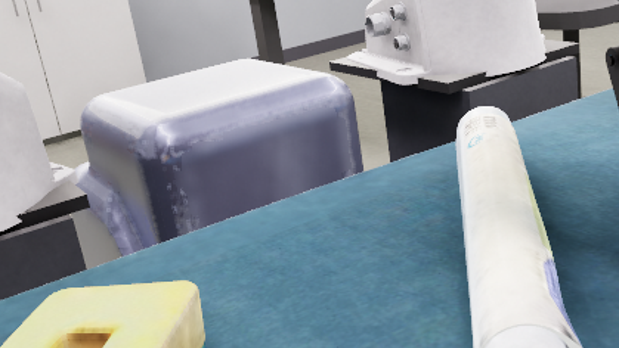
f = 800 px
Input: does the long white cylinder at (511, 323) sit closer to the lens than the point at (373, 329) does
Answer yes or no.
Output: yes
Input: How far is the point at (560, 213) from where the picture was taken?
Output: about 43.7 centimeters
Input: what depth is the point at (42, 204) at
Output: about 56.4 centimeters
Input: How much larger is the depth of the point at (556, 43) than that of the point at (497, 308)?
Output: about 52.1 centimeters
